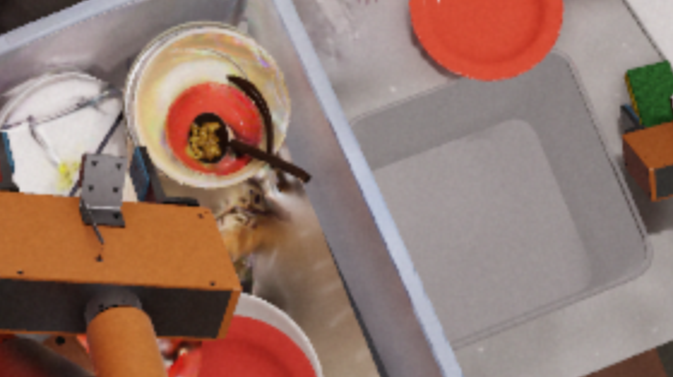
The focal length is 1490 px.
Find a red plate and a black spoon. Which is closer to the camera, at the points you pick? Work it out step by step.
Red plate: at (462, 10), depth ≈ 183.8 cm
Black spoon: at (205, 130), depth ≈ 158.4 cm
Depths: 158.4 < 183.8
Answer: black spoon
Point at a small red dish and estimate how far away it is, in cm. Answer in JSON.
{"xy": [176, 133], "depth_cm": 158.6}
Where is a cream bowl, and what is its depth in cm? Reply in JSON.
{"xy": [152, 109], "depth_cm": 157.7}
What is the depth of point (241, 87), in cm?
160.2
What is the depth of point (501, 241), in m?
2.03
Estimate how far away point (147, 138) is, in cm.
156.1
